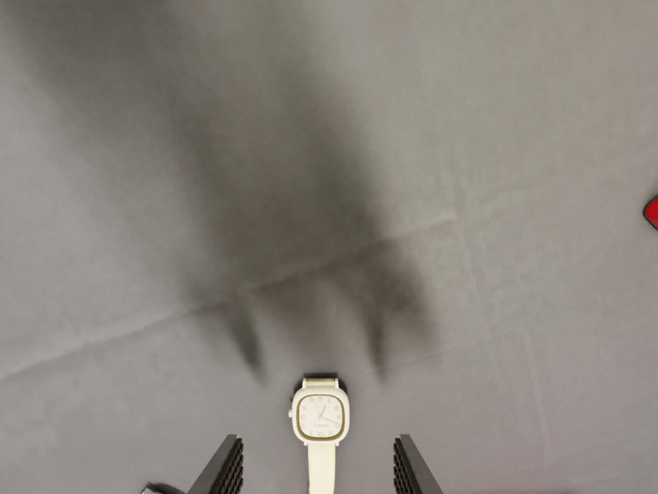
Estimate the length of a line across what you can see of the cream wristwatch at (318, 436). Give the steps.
Physical size: about 2.9 cm
Edges: (296, 436), (345, 436)
Apparent size = 345 - 296 = 49 px
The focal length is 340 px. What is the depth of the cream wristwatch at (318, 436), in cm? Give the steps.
Distance from the camera = focal length * physical size / apparent size = 340 * 2.9 / 49 = 20.1 cm
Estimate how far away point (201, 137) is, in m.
0.167
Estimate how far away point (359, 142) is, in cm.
16.8
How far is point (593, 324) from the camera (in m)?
0.200
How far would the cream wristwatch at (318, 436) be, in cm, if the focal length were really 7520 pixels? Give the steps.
Distance from the camera = focal length * physical size / apparent size = 7520 * 2.9 / 49 = 445.1 cm
